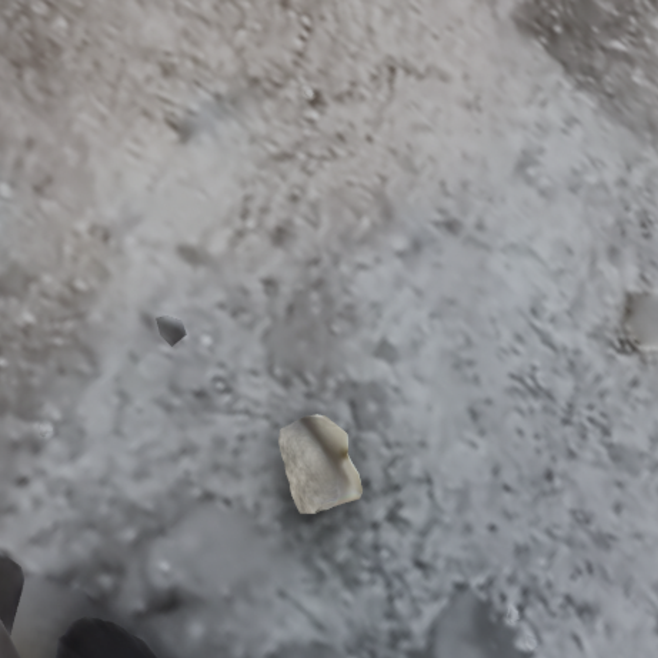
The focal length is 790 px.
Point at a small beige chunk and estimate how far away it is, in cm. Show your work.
Pixel: (316, 473)
Edge pixels: (305, 417), (332, 508)
Span in the image = sqrt((332 - 305)^2 + (508 - 417)^2) = 95 px
True span: about 4.0 cm
Distance = focal length * true span / span in the image = 790 * 4.0 / 95 = 33.3 cm
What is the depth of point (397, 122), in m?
0.431
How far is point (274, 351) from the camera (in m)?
0.375
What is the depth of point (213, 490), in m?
0.349
